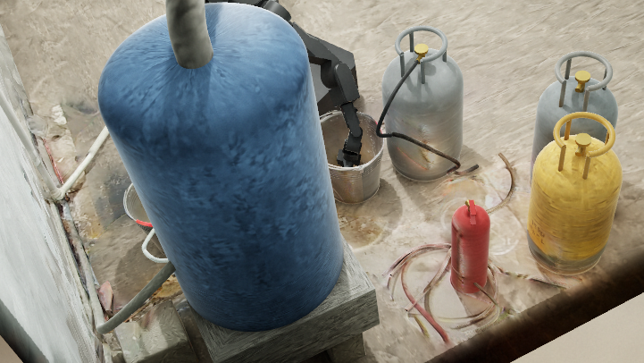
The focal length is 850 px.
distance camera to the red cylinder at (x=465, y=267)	3.28 meters.
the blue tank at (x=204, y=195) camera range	2.35 meters.
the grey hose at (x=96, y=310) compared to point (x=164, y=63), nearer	Point (x=164, y=63).
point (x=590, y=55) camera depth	3.23 meters.
